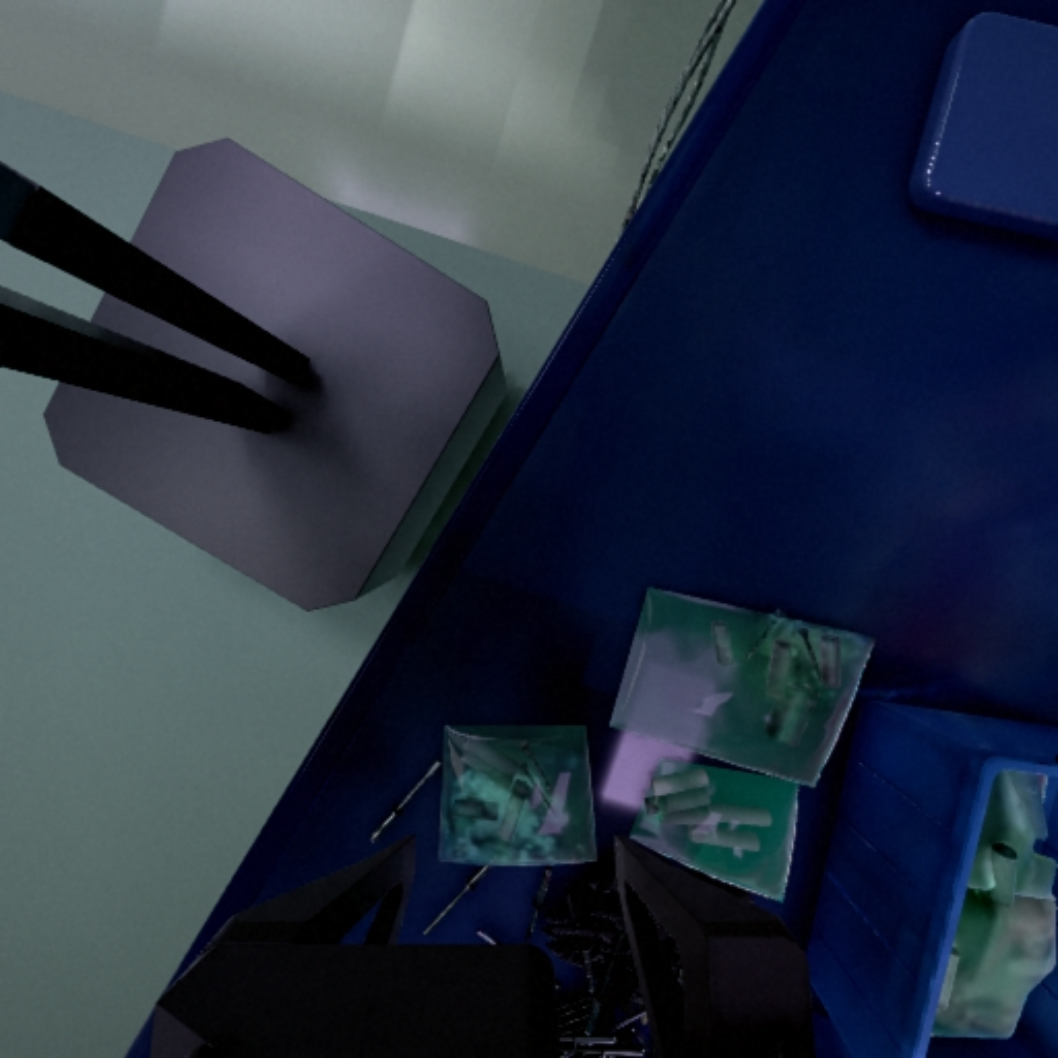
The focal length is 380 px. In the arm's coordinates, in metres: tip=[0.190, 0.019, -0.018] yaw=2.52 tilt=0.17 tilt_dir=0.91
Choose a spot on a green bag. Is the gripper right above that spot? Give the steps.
Green bag: pixel (546, 815)
Spot straight below the gripper: (516, 831)
Error right in the image: about 0.013 m
Error up in the image: about 0.007 m
Image right, in the arm's axes = (cos(yaw), sin(yaw)) = (cos(2.52), sin(2.52)) = (-0.813, 0.582)
Image up, in the arm's axes = (-sin(yaw), cos(yaw)) = (-0.582, -0.813)
Move = error right * image right + error up * image up = 0.013 * (-0.813, 0.582) + 0.007 * (-0.582, -0.813) = (-0.015, 0.002) m
New position = tip + move = (0.190, 0.019) + (-0.015, 0.002) = (0.175, 0.021) m
Length of the move = sqrt((-0.015)^2 + 0.002^2) = 0.015 m
Lined up (within 0.02 m)? 0.015 < 0.02, so yes
